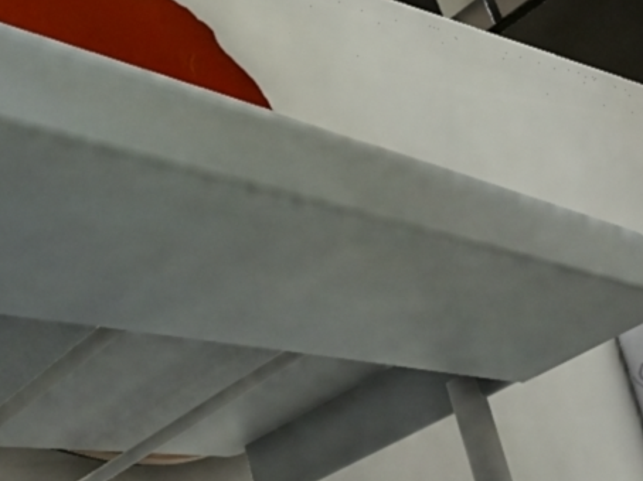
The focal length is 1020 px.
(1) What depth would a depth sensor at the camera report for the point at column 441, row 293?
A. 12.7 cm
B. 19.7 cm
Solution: A
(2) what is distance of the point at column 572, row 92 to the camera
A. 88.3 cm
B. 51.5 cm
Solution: B
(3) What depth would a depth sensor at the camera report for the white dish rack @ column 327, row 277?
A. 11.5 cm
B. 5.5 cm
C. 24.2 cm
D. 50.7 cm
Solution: A
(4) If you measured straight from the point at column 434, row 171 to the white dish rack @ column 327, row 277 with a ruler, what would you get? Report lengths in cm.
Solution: 1.8 cm.
